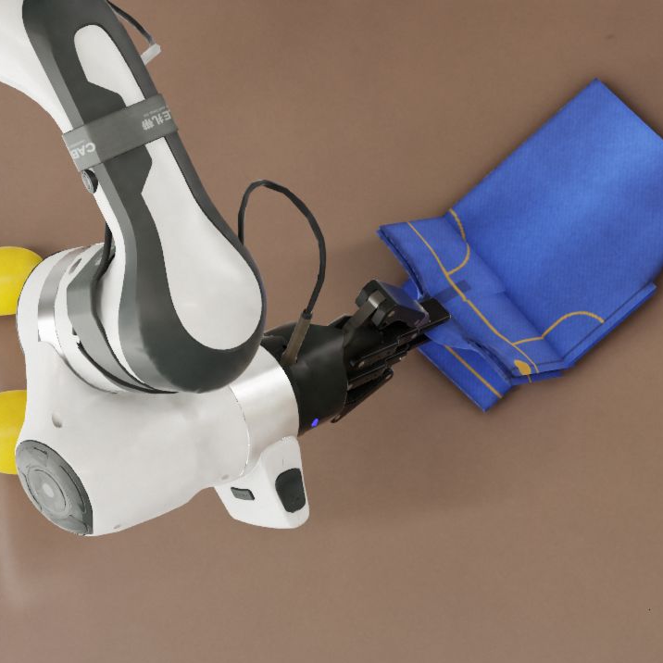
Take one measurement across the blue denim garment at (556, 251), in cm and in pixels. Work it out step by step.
Physical size: about 16.2 cm
Endpoints: (498, 165), (611, 330)
Size in the image = sqrt((611 - 498)^2 + (330 - 165)^2) = 200 px
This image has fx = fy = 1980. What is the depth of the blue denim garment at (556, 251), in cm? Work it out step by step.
Depth = focal length * physical size / size in the image = 1980 * 16.2 / 200 = 160.4 cm
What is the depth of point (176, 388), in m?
1.181
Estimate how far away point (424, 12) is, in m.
1.617
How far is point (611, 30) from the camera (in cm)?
156.7
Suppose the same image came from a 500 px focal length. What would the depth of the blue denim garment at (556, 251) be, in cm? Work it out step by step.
Depth = focal length * physical size / size in the image = 500 * 16.2 / 200 = 40.5 cm
